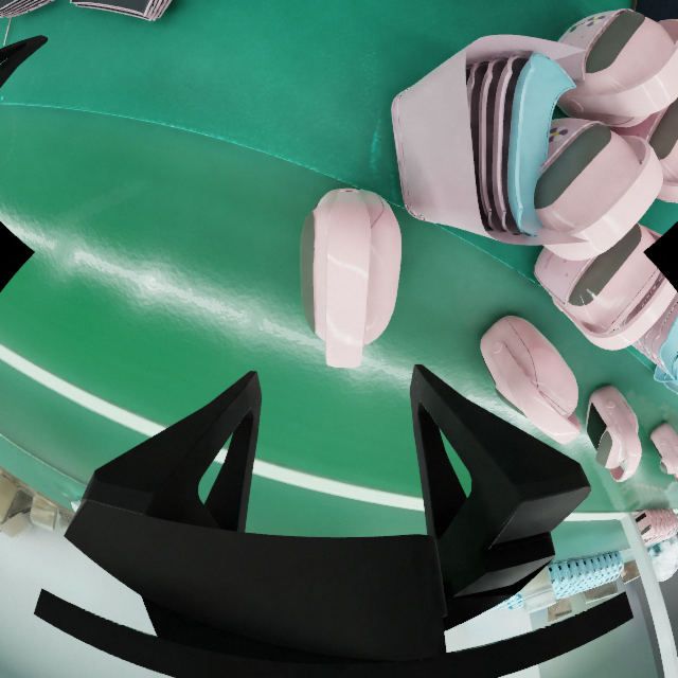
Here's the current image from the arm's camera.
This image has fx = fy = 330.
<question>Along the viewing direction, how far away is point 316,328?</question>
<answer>23.1 cm</answer>
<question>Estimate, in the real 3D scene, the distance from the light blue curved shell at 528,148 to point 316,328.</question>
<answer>18.6 cm</answer>
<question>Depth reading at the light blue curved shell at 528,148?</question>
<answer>15.5 cm</answer>
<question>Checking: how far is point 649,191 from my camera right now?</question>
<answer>11.6 cm</answer>
